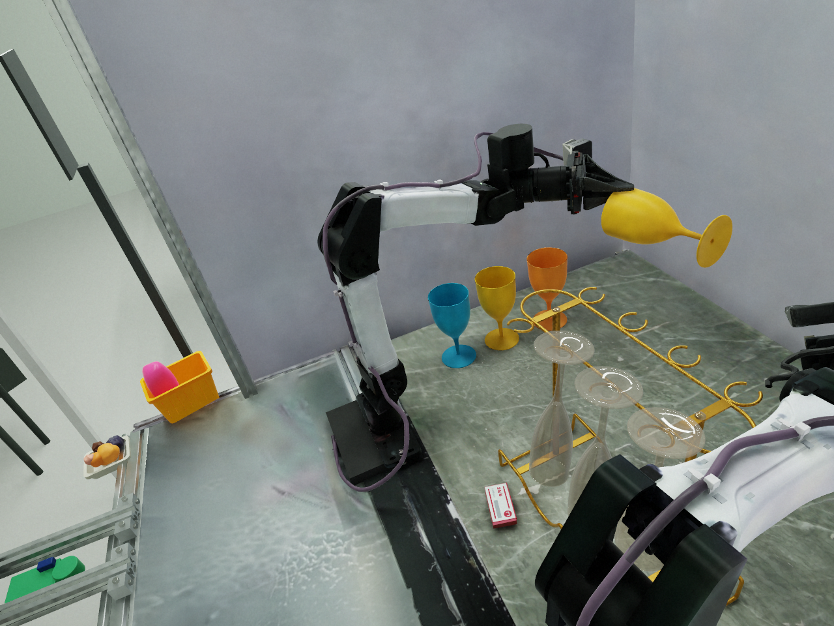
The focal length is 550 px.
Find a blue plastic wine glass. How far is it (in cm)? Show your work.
Pixel: (444, 307)
Edge pixels: (445, 283), (464, 367)
Span in the image = √((464 − 445)² + (367 − 283)²) = 86 px
Actual span ≈ 18.3 cm
Depth = focal length × actual span / span in the image = 550 × 18.3 / 86 = 117.0 cm
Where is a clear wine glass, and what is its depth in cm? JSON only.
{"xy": [647, 423], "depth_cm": 54.7}
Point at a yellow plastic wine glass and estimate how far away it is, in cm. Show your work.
Pixel: (620, 221)
Edge pixels: (605, 204), (727, 245)
Span in the image = √((727 − 605)² + (245 − 204)²) = 129 px
Actual span ≈ 18.2 cm
Depth = focal length × actual span / span in the image = 550 × 18.2 / 129 = 77.6 cm
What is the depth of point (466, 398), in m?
1.094
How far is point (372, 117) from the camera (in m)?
1.046
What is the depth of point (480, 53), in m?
1.059
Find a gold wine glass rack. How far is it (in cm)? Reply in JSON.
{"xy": [713, 411], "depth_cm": 55.9}
